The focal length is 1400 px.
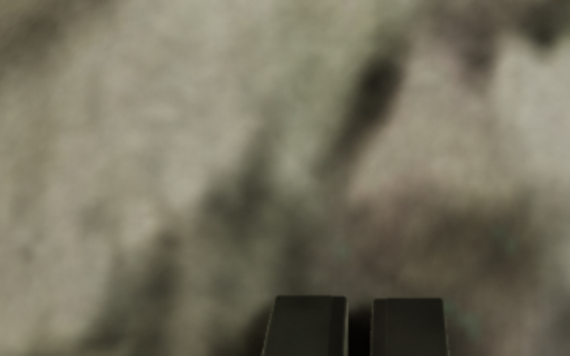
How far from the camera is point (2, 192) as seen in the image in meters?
0.138

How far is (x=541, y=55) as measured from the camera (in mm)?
138

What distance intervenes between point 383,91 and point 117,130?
1.04 inches

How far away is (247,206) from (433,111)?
0.067 feet

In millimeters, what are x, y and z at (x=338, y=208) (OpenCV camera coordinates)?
(5, 3, 137)

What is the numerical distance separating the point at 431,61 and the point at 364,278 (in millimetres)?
23

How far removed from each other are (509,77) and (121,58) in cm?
3.9

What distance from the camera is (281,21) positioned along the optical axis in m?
0.144

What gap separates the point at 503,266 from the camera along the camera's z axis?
129 millimetres

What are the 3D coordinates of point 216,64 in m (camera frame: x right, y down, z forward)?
(-0.007, -0.012, 0.143)

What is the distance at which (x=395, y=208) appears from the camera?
0.444ft

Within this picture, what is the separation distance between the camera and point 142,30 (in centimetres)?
14.3

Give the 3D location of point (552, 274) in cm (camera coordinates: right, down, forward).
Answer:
(2.5, 0.9, 12.8)

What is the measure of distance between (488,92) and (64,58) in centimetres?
4.3

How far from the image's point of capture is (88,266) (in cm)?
13.3

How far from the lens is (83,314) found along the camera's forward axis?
0.130 meters

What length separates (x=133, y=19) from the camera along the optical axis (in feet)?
0.471
